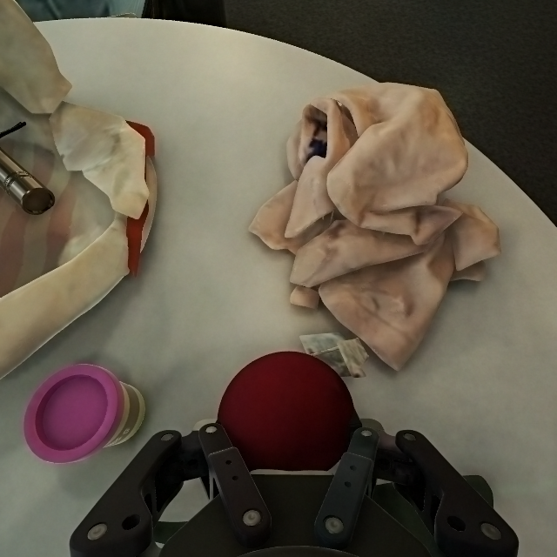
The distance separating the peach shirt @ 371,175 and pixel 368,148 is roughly 1.9 cm.
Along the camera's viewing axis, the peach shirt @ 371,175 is 23.3 cm out.
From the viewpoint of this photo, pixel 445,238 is 24.8 cm away.
